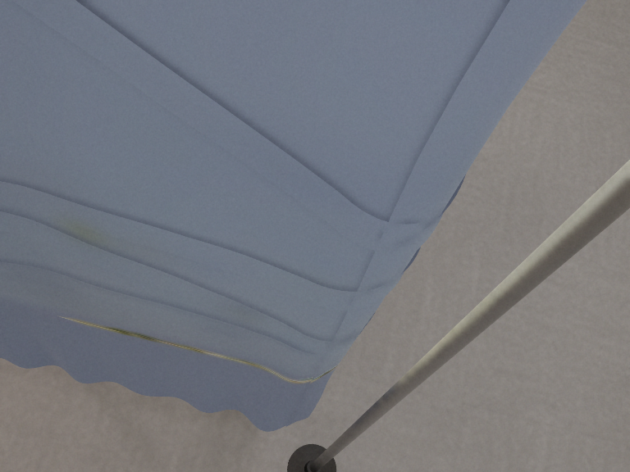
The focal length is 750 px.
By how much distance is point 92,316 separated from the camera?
3.728ft

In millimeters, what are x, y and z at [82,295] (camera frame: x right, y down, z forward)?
(-333, 85, 1079)

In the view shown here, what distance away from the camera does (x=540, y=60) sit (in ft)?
1.712

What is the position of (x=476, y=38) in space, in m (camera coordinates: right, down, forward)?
(0.093, -0.115, 0.437)

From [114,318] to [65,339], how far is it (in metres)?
0.218

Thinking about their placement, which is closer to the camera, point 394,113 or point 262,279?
point 394,113

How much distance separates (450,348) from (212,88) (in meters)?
0.386

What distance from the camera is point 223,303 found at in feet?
3.197

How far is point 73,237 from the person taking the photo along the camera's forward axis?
906 millimetres

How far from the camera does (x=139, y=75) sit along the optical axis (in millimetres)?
566

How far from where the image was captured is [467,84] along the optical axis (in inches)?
19.14

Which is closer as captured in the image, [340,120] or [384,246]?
[340,120]

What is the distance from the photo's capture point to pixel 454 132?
0.552 metres

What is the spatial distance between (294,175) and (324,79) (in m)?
0.144

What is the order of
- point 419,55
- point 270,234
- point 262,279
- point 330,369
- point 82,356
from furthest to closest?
point 82,356 > point 330,369 > point 262,279 > point 270,234 > point 419,55

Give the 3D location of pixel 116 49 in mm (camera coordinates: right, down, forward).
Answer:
(-143, -135, 546)

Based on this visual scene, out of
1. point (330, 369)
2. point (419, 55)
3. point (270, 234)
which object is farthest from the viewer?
point (330, 369)

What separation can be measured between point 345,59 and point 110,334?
0.851 meters

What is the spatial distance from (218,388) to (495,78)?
99.9 cm

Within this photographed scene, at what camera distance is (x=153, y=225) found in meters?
0.817

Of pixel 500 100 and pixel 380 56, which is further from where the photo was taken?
pixel 500 100

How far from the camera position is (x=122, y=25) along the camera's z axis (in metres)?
0.517

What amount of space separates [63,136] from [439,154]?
0.347 meters
